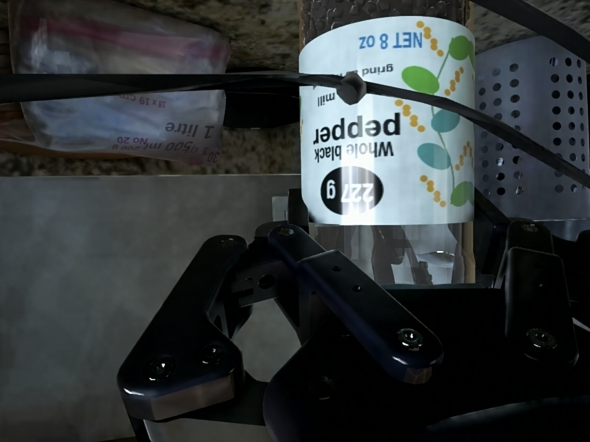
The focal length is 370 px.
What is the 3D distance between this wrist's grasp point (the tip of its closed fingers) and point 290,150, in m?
0.407

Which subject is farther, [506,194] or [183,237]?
[183,237]

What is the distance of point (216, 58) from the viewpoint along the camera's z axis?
0.341 m

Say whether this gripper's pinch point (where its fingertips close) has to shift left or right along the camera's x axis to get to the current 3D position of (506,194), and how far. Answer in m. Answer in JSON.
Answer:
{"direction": "right", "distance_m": 0.174}

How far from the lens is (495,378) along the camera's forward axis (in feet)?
0.237

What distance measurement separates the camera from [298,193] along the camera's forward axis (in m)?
0.155

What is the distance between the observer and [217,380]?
72mm

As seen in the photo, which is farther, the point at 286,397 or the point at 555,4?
the point at 555,4

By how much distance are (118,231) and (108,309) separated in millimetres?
113

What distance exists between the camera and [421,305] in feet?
0.301

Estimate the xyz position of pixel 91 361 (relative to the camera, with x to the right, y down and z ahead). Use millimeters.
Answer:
(-286, 197, 523)

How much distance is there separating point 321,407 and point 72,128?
0.316 meters

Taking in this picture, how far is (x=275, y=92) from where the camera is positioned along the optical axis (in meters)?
0.400

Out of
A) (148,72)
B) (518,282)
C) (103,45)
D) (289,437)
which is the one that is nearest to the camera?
(289,437)

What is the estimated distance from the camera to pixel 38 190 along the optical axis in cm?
51.1

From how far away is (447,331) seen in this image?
83mm

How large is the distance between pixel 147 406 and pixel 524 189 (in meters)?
0.391

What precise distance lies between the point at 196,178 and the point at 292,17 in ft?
0.982

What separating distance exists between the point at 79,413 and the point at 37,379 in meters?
0.073

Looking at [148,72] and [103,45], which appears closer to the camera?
[103,45]

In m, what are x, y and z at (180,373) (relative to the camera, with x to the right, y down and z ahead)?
(-0.022, 0.029, 0.072)

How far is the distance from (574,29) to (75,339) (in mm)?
609

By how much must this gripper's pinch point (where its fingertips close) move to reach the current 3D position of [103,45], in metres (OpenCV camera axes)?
(-0.180, -0.123, 0.109)

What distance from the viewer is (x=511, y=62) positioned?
367mm

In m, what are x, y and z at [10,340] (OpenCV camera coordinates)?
(-0.384, 0.162, 0.503)

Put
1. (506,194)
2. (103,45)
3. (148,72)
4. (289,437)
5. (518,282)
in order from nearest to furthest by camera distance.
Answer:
1. (289,437)
2. (518,282)
3. (103,45)
4. (148,72)
5. (506,194)

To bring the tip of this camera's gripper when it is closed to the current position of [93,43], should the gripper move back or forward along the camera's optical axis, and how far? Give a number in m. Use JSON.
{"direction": "forward", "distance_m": 0.105}
